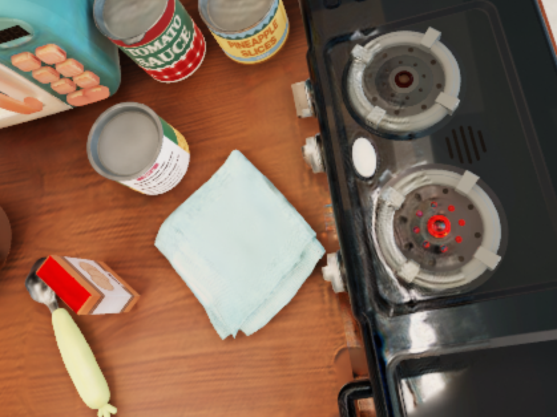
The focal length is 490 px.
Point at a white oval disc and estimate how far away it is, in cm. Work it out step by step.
Location: (364, 149)
Edges: (364, 138), (364, 176)
Span in pixels = 176 − 138 = 38 px
Real span ≈ 2.9 cm
Distance from the camera = focal length × real span / span in pixels = 490 × 2.9 / 38 = 37.4 cm
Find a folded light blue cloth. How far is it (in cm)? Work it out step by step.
Location: (261, 262)
Edges: (186, 200), (288, 302)
Span in pixels = √((288 − 186)² + (302 − 200)²) = 144 px
Real span ≈ 12.2 cm
Distance from the camera = focal length × real span / span in pixels = 490 × 12.2 / 144 = 41.5 cm
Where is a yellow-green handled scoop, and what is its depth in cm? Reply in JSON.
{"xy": [92, 379], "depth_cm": 38.4}
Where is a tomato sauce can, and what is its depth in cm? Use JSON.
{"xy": [165, 47], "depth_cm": 40.0}
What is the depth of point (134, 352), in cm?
39.9
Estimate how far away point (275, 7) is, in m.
0.392
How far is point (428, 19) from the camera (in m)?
0.373
